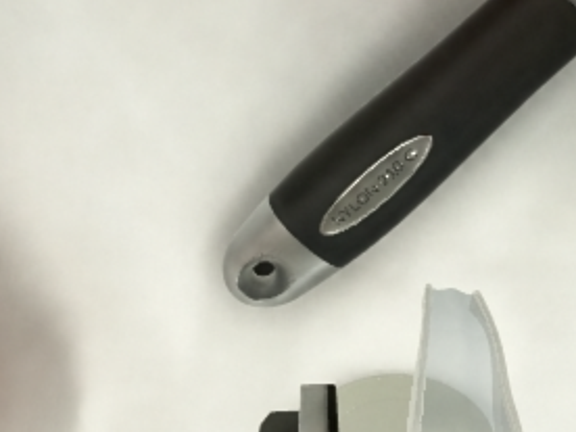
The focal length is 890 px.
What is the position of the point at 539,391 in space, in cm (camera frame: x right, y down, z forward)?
(8.0, 5.6, 27.6)

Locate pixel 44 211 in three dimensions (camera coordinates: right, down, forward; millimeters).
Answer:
(-71, -1, 260)

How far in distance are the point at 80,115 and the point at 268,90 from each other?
0.052 m

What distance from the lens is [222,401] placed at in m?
0.287

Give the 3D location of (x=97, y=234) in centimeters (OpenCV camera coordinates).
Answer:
(-5.6, 0.6, 26.3)

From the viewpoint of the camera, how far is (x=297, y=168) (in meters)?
0.233

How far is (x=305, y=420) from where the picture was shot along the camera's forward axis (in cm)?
14.0

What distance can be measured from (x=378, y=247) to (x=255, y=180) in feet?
0.133

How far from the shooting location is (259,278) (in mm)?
256

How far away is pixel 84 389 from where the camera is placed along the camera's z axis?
28.9 centimetres

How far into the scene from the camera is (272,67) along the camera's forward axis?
0.237 metres

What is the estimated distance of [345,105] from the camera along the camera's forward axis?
240 millimetres

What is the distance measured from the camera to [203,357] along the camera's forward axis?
11.02 inches

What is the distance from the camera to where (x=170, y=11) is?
232 millimetres

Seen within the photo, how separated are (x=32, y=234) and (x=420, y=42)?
124mm
